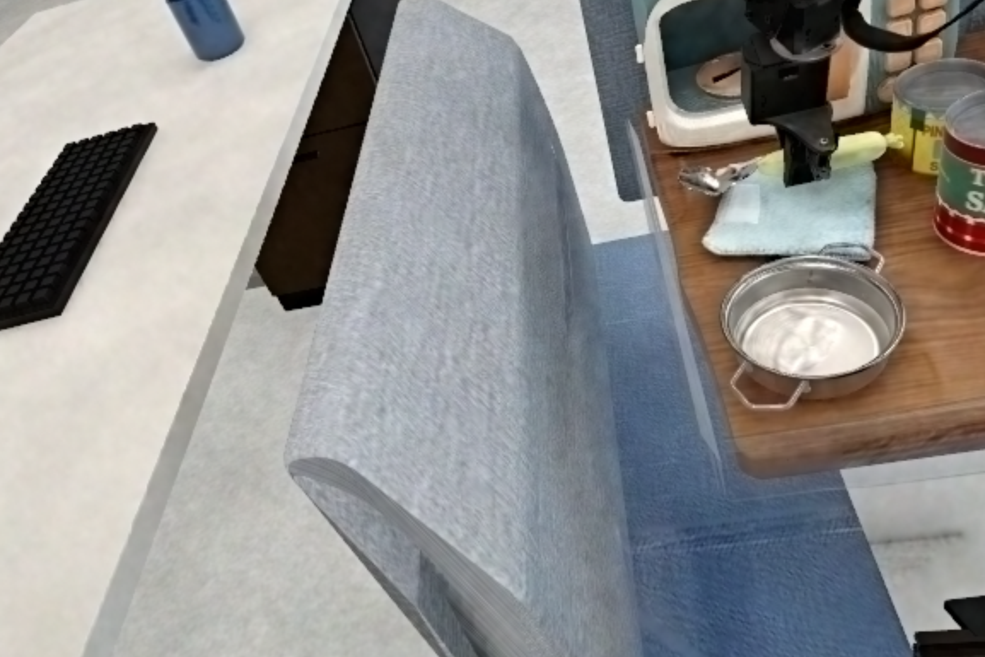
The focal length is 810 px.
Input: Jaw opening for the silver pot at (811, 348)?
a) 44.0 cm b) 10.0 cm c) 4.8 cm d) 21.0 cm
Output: b
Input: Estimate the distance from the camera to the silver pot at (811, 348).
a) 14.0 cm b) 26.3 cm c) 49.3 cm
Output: c
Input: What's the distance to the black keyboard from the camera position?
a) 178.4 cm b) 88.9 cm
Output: b
